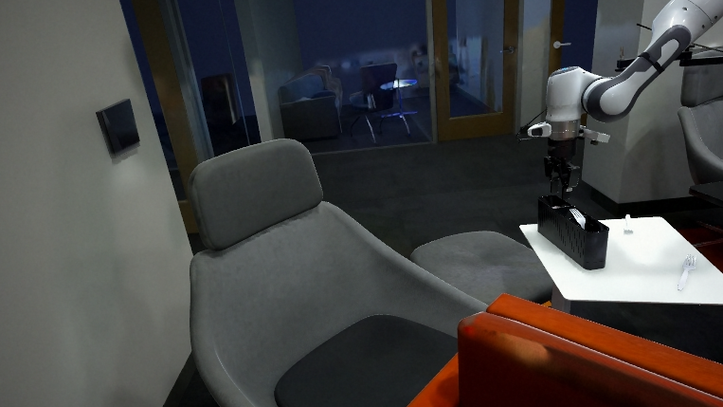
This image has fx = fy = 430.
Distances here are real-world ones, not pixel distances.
dist the spot at <281, 294> to the spot at <612, 288>	35 inches.
farther object (the spot at <322, 405> | the spot at <601, 380>)	The spot at <322, 405>.
the spot at <281, 294> z-depth	52 inches.
the spot at <405, 377> z-depth	46 inches.
camera range to the spot at <451, 393>	34 inches.
viewer distance to the spot at <612, 288>	41 inches.
the spot at <590, 297> range from camera	40 inches.
